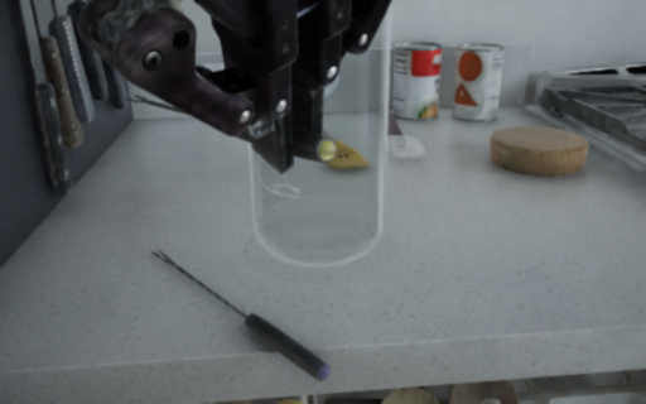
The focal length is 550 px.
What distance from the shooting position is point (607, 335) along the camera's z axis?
0.38m

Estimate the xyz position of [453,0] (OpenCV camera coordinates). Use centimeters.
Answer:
(21.6, -33.2, 91.2)

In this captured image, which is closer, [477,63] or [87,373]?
[87,373]

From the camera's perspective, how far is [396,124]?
84.4 centimetres

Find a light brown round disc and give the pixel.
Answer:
(572,148)

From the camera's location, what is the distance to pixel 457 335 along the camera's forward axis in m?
0.37

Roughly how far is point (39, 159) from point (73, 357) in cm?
27.1

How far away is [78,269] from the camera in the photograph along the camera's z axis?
18.13 inches

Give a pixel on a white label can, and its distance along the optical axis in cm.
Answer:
(478, 101), 85.8 cm

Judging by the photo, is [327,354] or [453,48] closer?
[327,354]

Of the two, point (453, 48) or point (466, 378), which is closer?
point (466, 378)

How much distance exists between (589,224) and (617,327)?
0.562 feet

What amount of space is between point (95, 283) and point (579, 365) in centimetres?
36.8

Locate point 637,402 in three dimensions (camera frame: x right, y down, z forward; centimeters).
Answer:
(26.9, 17.1, 47.1)

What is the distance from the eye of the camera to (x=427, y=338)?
14.50 inches

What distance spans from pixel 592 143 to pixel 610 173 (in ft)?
0.37

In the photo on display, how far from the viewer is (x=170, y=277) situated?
447mm

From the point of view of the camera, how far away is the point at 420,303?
0.41 meters

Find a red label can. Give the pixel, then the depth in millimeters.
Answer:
(409, 87), 869 millimeters

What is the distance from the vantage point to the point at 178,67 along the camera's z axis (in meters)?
0.16
